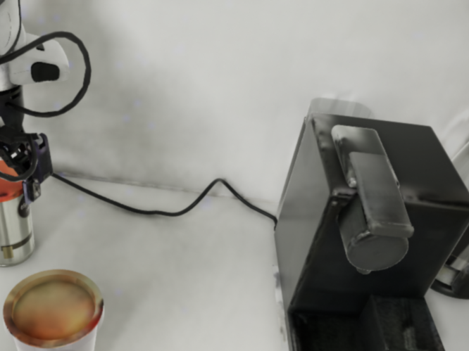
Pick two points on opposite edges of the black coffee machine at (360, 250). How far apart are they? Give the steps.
Physical size ~ 25.2 cm
Edge pixels: (274, 240), (445, 261)
Size in pixels = sqrt((445 - 274)**2 + (261 - 240)**2) = 172 px
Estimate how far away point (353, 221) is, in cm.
58.7
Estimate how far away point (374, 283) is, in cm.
70.0
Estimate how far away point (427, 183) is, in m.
0.64
